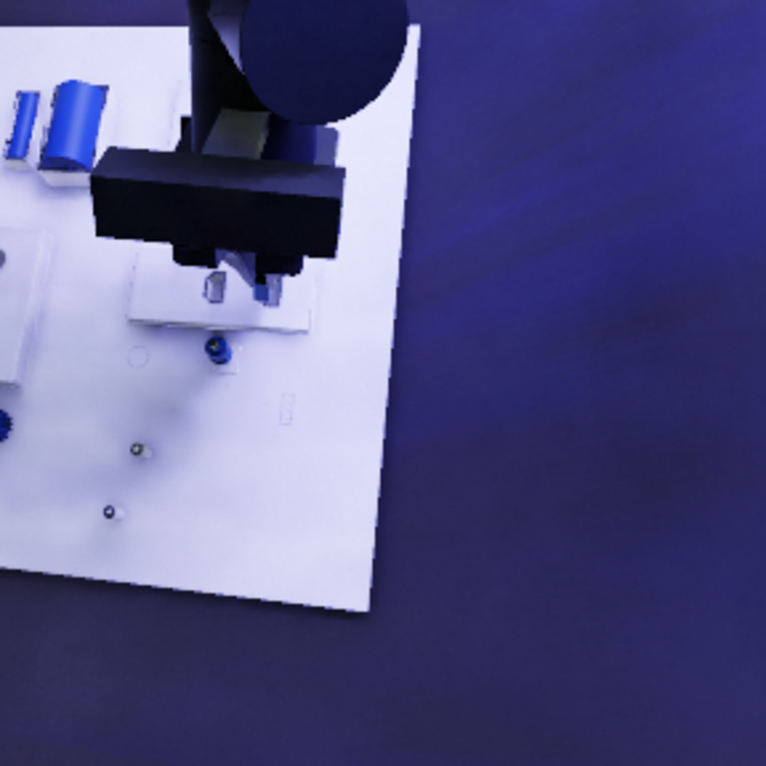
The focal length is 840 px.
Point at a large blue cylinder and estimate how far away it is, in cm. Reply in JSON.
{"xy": [78, 105], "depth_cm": 55.3}
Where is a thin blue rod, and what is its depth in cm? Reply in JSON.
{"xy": [22, 136], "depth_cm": 57.4}
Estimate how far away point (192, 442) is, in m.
0.512
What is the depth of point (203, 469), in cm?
50.6
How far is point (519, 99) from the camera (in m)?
0.546
